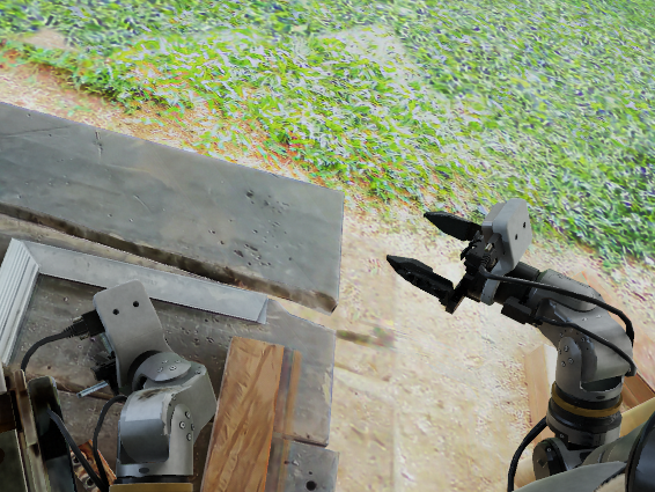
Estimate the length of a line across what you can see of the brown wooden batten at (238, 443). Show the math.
Physical size ~ 6.3 cm
Edges: (209, 439), (269, 448)
Size in pixels = sqrt((269 - 209)**2 + (448 - 439)**2) = 61 px
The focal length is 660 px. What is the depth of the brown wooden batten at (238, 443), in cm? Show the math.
Distance = focal length * physical size / size in pixels = 660 * 6.3 / 61 = 68.2 cm
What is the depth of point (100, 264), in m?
0.780
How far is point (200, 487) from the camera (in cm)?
67.6
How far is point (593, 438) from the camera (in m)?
0.643
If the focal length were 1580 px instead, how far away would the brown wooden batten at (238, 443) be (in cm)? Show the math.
Distance = focal length * physical size / size in pixels = 1580 * 6.3 / 61 = 163.2 cm
